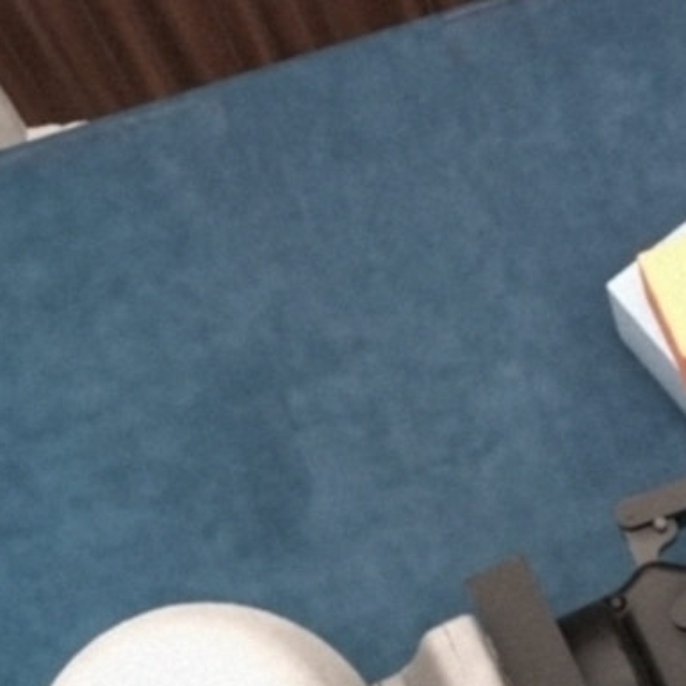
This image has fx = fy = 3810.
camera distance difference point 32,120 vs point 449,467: 0.78 meters
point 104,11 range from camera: 2.29 meters
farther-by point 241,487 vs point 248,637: 0.61 meters
